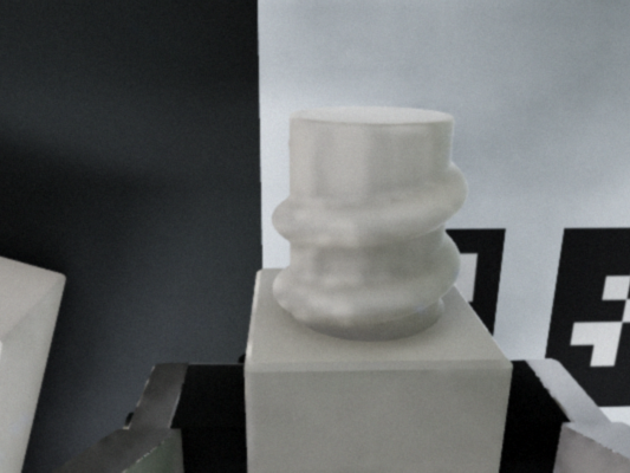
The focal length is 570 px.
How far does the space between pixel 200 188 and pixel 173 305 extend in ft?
0.092

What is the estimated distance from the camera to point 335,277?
6.6cm

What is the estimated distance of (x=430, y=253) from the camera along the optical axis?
0.067 meters

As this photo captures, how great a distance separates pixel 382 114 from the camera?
0.224ft

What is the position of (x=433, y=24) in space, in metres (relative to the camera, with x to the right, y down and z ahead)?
(0.023, -0.042, 0.112)

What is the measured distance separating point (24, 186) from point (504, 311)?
109mm

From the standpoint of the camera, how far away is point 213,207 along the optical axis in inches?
4.79

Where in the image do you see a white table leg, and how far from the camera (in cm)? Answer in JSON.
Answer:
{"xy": [354, 220], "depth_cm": 6.1}

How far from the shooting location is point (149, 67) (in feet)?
0.369

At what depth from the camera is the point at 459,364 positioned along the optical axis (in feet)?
0.207

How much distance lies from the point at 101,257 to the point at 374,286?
0.080m

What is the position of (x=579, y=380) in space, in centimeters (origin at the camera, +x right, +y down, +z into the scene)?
(6.5, 3.5, 14.0)

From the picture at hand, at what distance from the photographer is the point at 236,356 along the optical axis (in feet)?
0.436

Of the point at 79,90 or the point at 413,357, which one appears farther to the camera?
the point at 79,90

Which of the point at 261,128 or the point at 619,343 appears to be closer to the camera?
the point at 261,128

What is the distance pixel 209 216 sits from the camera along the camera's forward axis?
0.122 meters

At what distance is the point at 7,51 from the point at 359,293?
0.090 metres

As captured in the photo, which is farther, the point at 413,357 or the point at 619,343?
the point at 619,343
